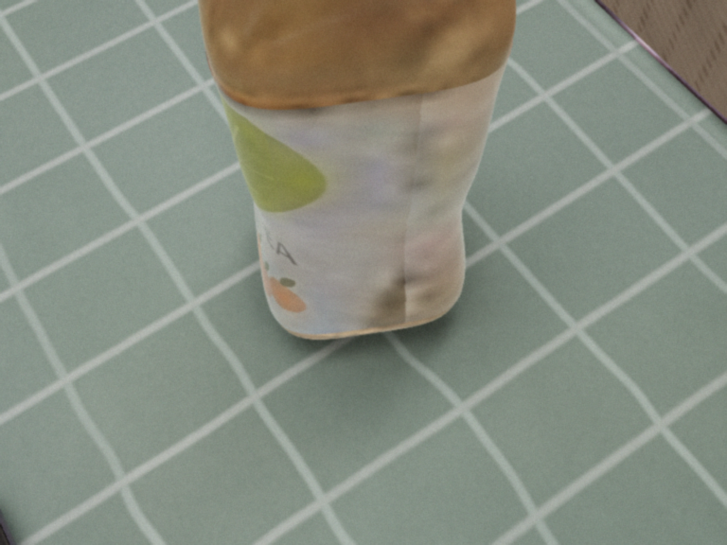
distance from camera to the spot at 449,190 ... 20.1 centimeters.
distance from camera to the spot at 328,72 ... 15.5 centimeters.
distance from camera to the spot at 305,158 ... 17.9 centimeters.
